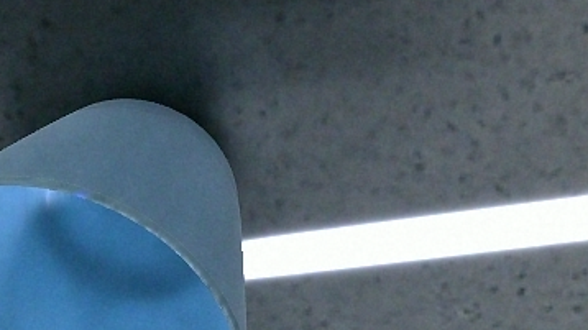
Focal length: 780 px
What is the range offset of the spot at <227, 187> behind the spot at <138, 192>? Answer in a sentence.
=> The spot at <227, 187> is farther by 51 mm.
Let me know the depth of the spot at <194, 20>. Answer in a sentence.
=> The spot at <194, 20> sits about 201 mm away.
Determine whether the spot at <232, 163> is located at a distance greater than 410 mm from the camera. Write 1 for yes and 0 for no.
=> 0
Please report the distance between the lens and the spot at <513, 74>. Answer in a sentence.
=> Its depth is about 204 mm.
Which of the spot at <212, 247> and the spot at <414, 58> is at the greater distance from the camera? Answer in a sentence.
=> It's the spot at <414, 58>.
How far is the spot at <227, 187> away from the spot at <232, 163>? Tell me briefly.
=> Estimated: 28 mm.
